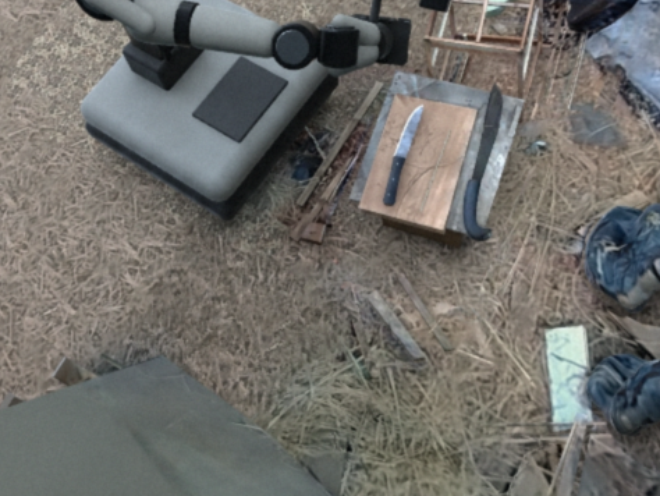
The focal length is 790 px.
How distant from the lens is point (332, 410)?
68.79 inches

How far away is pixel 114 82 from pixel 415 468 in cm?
115.8

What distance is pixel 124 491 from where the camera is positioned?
121.1 centimetres

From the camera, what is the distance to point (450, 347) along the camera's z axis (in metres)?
1.814

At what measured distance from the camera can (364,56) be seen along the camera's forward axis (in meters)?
1.135

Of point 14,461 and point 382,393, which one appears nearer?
point 14,461

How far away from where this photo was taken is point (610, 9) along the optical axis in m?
2.072

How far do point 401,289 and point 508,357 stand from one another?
28.6 centimetres

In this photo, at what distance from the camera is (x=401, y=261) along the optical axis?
191.5 cm

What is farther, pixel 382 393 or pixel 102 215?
pixel 102 215

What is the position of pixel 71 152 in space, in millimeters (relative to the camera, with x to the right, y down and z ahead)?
(-704, -260, 2118)

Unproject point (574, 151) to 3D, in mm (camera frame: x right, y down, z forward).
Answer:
(603, -240, 1987)

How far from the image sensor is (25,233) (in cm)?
203.5

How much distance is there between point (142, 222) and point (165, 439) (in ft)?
2.385

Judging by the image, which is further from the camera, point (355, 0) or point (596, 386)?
point (355, 0)

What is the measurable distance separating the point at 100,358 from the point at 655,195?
1378 mm

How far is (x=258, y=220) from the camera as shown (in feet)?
6.529
